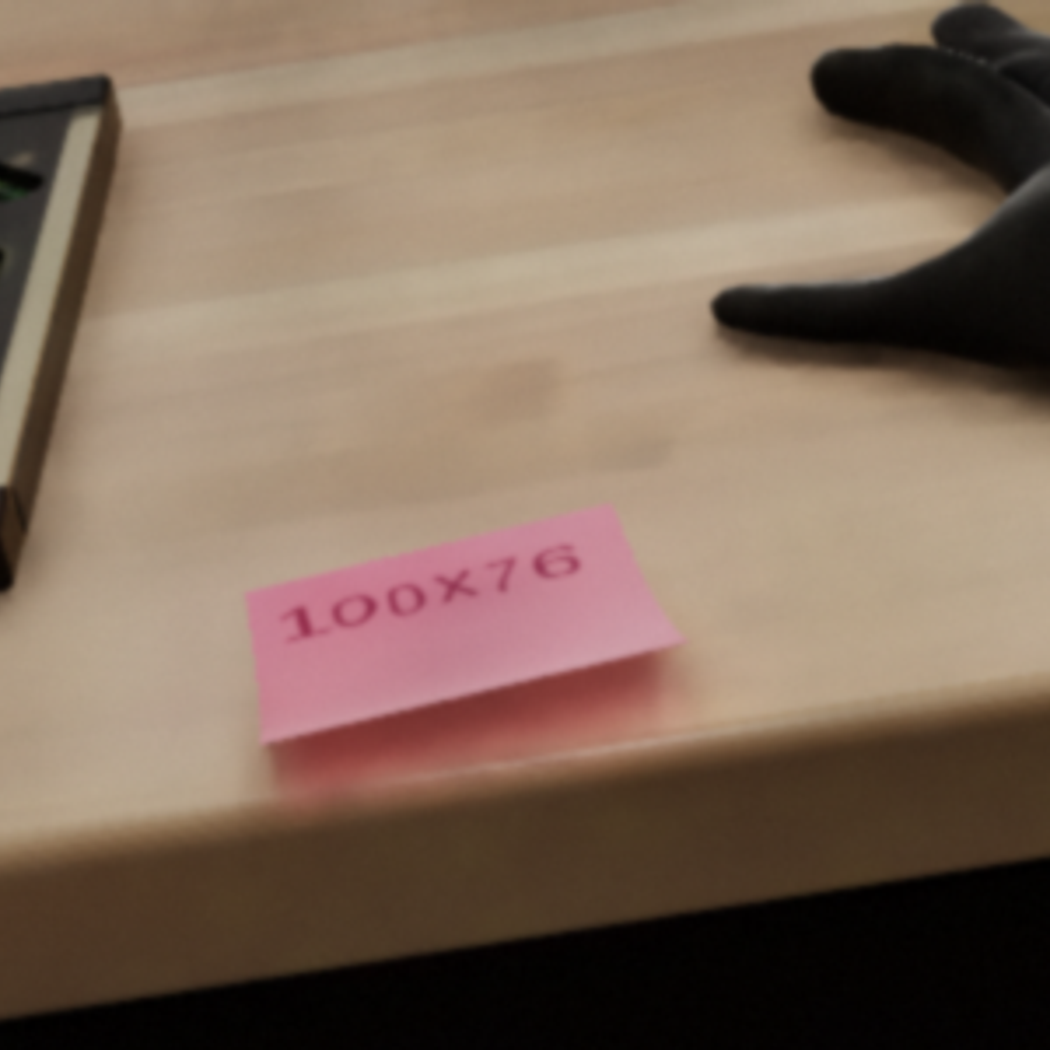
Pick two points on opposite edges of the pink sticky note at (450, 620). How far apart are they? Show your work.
Actual size ≈ 7.5 cm
Opposite edges: (255, 667), (643, 574)
Size in the image = √((643 - 255)² + (667 - 574)²) = 399 px
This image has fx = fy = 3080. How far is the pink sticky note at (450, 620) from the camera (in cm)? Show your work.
Distance from the camera = focal length · actual size / size in the image = 3080 · 7.5 / 399 = 57.9 cm
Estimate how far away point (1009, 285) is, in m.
0.622
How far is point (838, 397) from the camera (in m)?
0.637
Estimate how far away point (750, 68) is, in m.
0.779
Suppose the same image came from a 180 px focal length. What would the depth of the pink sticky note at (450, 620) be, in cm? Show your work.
Distance from the camera = focal length · actual size / size in the image = 180 · 7.5 / 399 = 3.4 cm
